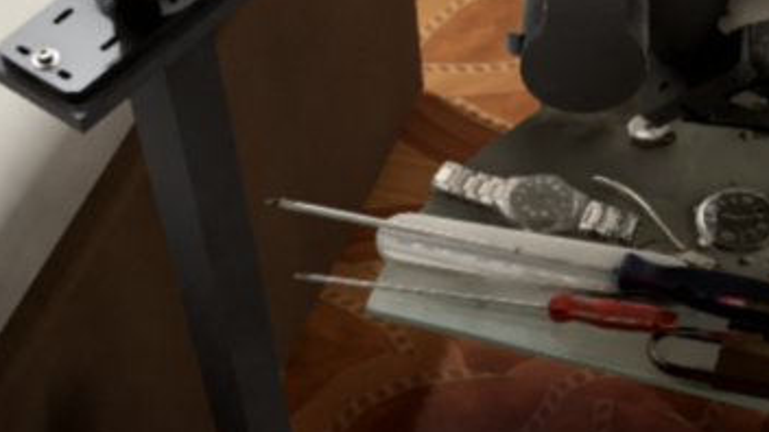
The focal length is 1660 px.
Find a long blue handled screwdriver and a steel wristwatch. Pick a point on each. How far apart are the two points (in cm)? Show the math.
Long blue handled screwdriver: at (726, 300), depth ≈ 82.6 cm
Steel wristwatch: at (540, 214), depth ≈ 88.7 cm
Gap across the image ≈ 10.1 cm
Depth gap = 88.7 - 82.6 = 6.1 cm
Distance = √(gap across the image² + depth gap²) = √(10.1² + 6.1²) = 11.8 cm
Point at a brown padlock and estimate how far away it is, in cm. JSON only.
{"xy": [752, 363], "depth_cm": 82.5}
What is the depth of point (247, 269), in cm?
122.6
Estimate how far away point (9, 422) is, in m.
1.234
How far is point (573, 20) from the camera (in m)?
0.714
